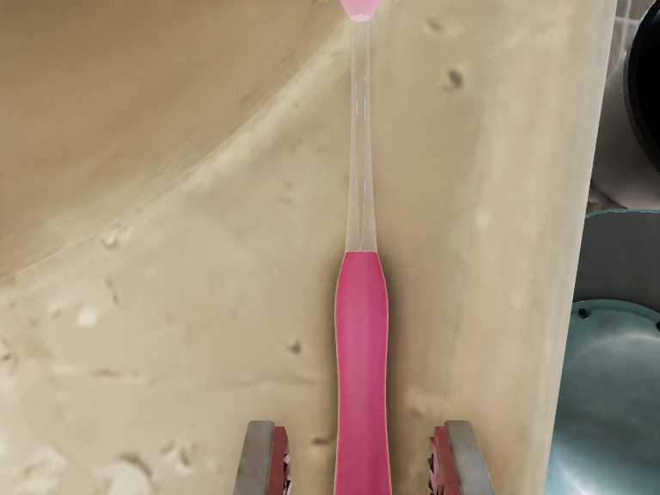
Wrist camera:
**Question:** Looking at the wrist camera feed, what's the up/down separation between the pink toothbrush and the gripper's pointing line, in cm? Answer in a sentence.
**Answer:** The up/down move of the end effector in its own frame that lines it up with the pink toothbrush is 2.1 cm up.

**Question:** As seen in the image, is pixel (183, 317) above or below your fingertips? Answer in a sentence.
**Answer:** In the image, pixel (183, 317) is above the fingertips.

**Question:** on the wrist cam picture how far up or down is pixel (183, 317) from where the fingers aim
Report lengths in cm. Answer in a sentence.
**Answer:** To bring the jaws onto pixel (183, 317) vertically in the wrist view, the gripper should travel 1.2 cm up.

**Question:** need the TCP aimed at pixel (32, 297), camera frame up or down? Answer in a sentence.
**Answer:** For the fingers to point right at pixel (32, 297), the wrist-cam view says move up.

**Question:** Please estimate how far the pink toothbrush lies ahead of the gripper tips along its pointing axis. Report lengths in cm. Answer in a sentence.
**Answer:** The forward distance from the fingertips along the gripper's pointing direction to the pink toothbrush is 3.2 cm.

